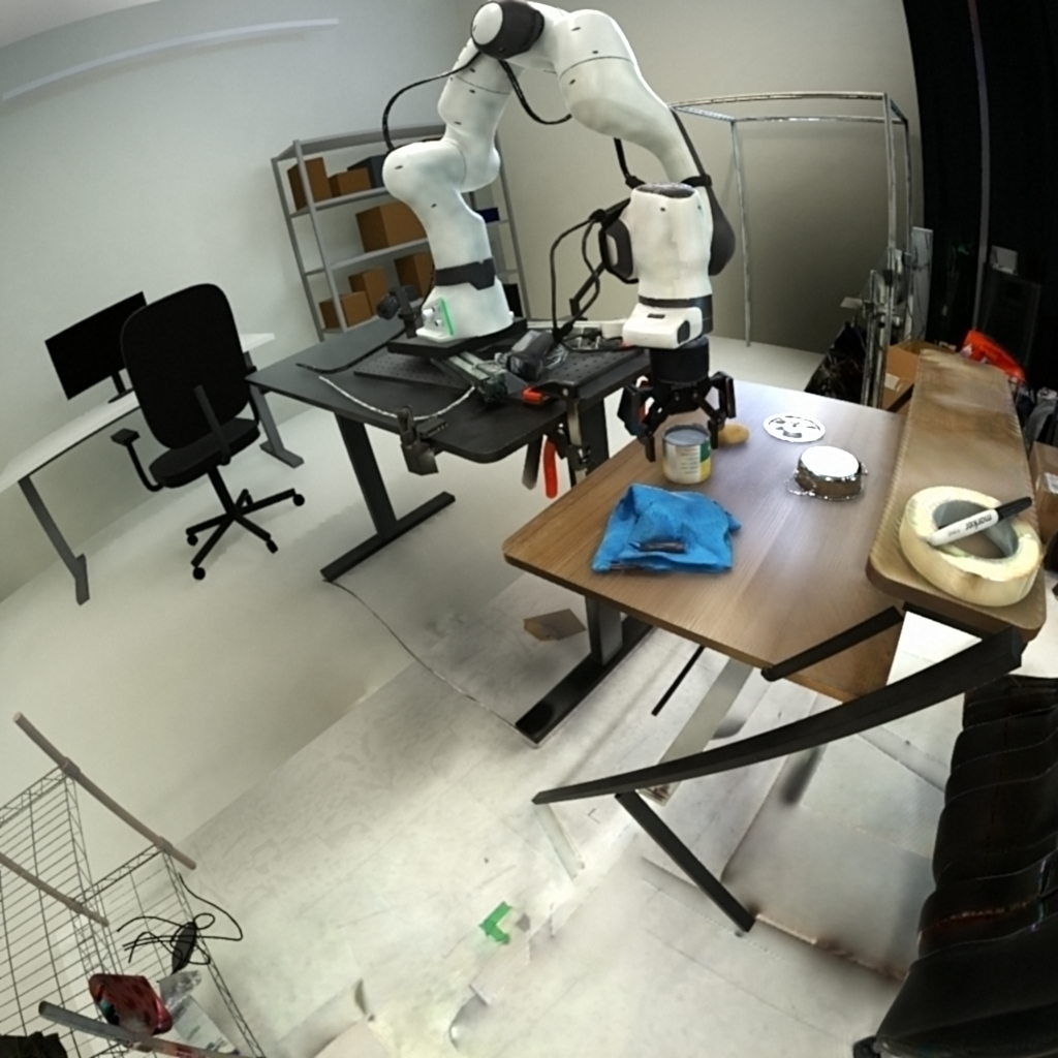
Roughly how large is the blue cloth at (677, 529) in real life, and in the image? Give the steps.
Physical span ≈ 14.1 cm
Opposite edges: (607, 527), (729, 532)
Span in the image = √((729 − 607)² + (532 − 527)²) = 122 px
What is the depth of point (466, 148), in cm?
78.9
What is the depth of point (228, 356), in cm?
173.9
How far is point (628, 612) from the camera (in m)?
0.524
